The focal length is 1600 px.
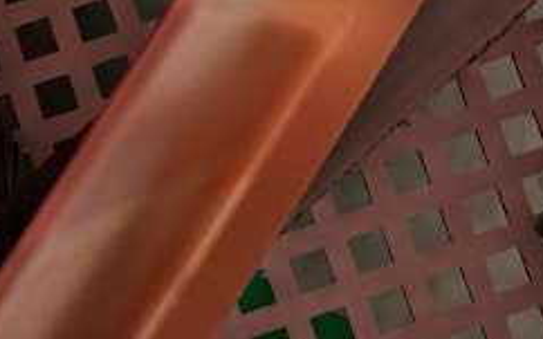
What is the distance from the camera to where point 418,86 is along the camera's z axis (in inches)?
14.45

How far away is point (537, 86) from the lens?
52.3 centimetres

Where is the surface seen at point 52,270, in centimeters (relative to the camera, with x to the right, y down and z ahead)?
(-4.7, 2.2, 34.3)

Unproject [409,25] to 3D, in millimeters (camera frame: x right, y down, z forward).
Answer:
(32, -33, 369)

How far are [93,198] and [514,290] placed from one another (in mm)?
207

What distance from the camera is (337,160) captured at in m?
0.36

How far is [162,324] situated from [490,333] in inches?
7.61

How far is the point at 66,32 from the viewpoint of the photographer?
1.680ft

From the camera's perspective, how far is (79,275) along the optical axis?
34.4 cm

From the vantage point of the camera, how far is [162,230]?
1.136ft

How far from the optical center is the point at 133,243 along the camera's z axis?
1.133 ft

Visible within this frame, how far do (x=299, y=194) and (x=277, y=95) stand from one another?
22mm

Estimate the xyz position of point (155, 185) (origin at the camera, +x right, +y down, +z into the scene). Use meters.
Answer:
(-0.025, 0.003, 0.347)

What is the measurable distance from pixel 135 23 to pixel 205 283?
18.6 centimetres

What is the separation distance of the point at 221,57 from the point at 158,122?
0.79 inches

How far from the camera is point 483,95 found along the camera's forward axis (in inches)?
20.51

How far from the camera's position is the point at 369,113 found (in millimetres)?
365
